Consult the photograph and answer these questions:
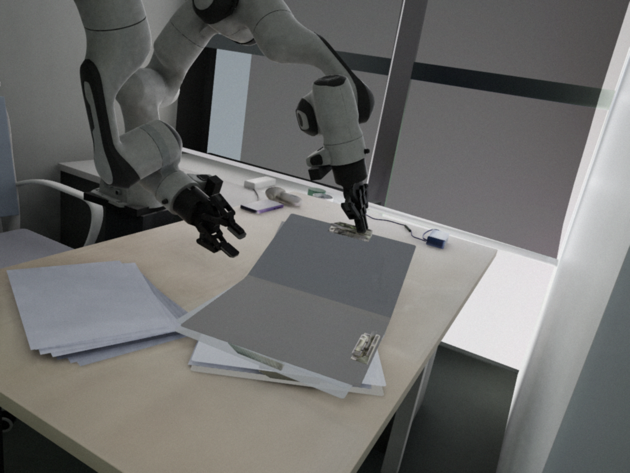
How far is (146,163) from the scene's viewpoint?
3.333ft

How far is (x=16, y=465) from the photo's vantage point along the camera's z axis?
4.756 ft

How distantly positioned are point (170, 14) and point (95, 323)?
2096 mm

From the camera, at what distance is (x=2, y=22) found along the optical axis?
1.80m

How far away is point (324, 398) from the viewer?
30.52 inches

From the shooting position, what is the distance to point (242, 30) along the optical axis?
1.27 metres

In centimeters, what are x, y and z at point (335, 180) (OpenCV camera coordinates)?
(4.6, -12.3, 110.4)

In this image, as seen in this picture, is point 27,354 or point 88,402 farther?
point 27,354

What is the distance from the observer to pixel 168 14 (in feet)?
8.12

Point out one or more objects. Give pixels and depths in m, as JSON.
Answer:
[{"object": "grey open folder", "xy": [304, 305], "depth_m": 0.973}]

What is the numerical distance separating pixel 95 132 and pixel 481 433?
5.681 feet

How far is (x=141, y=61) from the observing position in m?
0.92

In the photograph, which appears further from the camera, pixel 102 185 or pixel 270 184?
pixel 270 184

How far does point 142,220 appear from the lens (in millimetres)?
1441

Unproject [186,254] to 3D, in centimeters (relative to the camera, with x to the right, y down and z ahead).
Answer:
(-31.5, 4.4, 122.2)

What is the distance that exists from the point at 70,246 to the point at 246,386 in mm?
1804

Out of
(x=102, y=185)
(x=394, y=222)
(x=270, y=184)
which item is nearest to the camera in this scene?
(x=102, y=185)

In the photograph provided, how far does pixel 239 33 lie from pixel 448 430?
1578 millimetres
